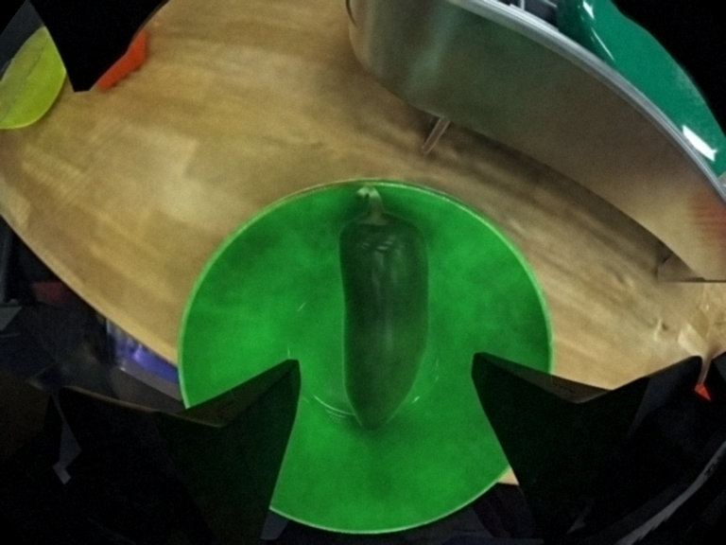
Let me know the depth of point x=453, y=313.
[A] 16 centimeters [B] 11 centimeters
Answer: [A] 16 centimeters
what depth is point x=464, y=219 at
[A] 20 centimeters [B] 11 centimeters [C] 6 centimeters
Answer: [B] 11 centimeters
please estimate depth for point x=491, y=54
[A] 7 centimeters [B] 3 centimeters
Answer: [A] 7 centimeters
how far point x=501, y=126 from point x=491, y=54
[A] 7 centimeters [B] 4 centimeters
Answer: [B] 4 centimeters
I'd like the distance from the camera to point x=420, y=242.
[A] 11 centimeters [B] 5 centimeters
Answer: [A] 11 centimeters
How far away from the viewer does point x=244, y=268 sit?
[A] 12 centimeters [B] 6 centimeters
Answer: [A] 12 centimeters
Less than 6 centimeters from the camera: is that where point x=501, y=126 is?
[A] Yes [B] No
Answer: [B] No
